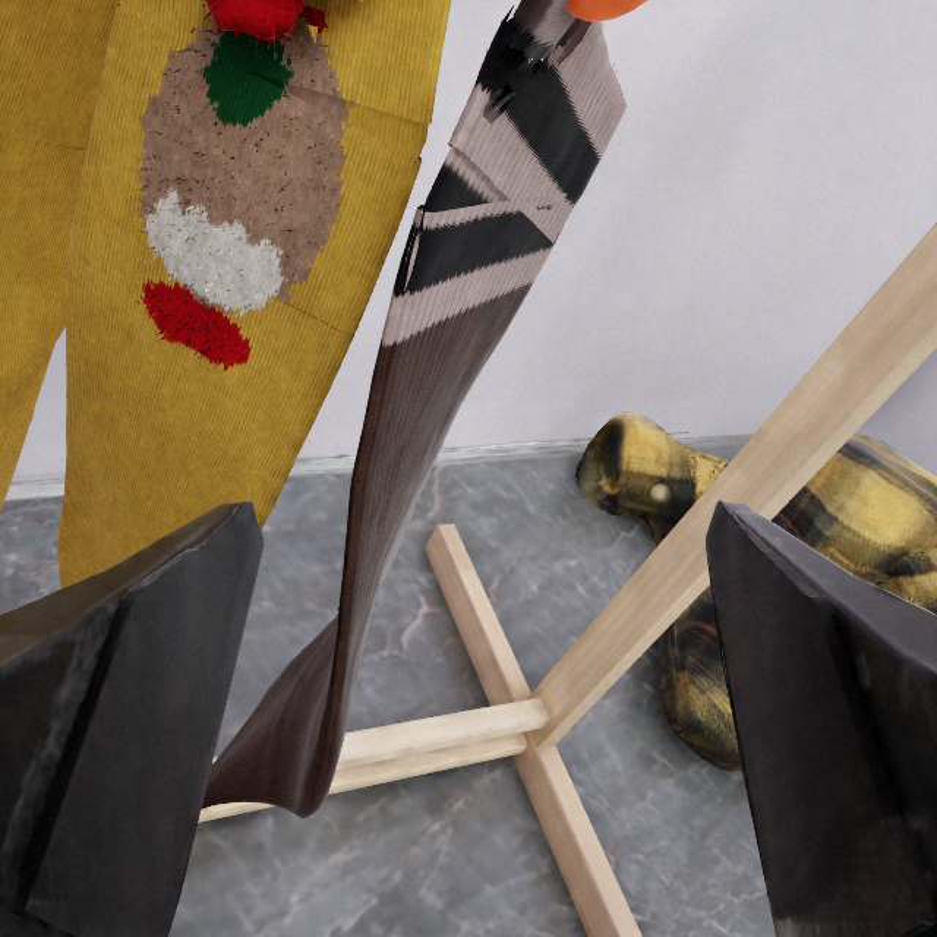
Q: Would you say the wooden rack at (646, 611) is left or right of the gripper?
A: Right
Q: Would you say the point at (719, 808) is left or right of the gripper?
A: Right
Q: Would you say the point at (210, 388) is left or right of the gripper?
A: Left
Q: Would you say the point at (413, 169) is left or right of the gripper?
A: Left
Q: How far in front of the end effector tip, along its axis, is the wooden rack in cm?
A: 9.7 cm
Q: Could you tell me how far to the left or right the brown sock at (441, 315) is from the fingers in cm?
A: Left: 0.7 cm
Q: How much more forward travel do the fingers need to be level with the brown sock at (441, 315) in cm?
A: 3.2 cm
